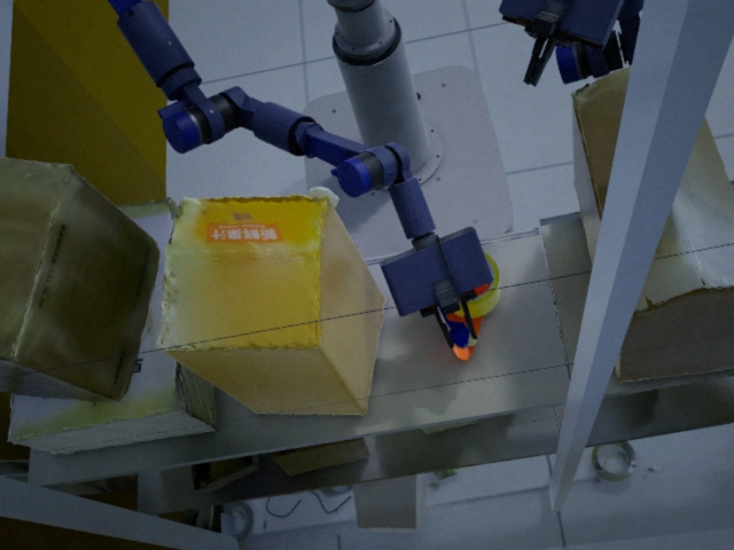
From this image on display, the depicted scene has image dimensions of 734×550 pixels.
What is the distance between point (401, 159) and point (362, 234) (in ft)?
3.345

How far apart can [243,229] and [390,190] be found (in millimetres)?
247

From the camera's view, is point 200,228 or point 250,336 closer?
point 250,336

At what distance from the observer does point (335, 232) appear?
1025mm

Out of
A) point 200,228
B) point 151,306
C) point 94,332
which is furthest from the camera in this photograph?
point 151,306

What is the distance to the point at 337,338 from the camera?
1.020 meters

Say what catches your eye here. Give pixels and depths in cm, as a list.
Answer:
- yellow cardboard box (276, 256): 95.3 cm

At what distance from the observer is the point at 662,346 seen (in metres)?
1.054

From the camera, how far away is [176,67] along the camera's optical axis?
125.3 centimetres

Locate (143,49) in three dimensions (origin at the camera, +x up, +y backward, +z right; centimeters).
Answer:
(36.5, -125.3, -36.1)

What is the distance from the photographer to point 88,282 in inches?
41.18

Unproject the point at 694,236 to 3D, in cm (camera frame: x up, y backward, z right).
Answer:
(4.6, -92.7, 39.2)

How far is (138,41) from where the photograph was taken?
4.110 feet

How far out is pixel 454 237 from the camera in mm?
1128

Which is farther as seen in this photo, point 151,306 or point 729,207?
point 151,306

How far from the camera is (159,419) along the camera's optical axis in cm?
116.8

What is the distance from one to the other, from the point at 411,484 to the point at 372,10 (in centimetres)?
117.0

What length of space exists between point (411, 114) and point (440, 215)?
0.305 m
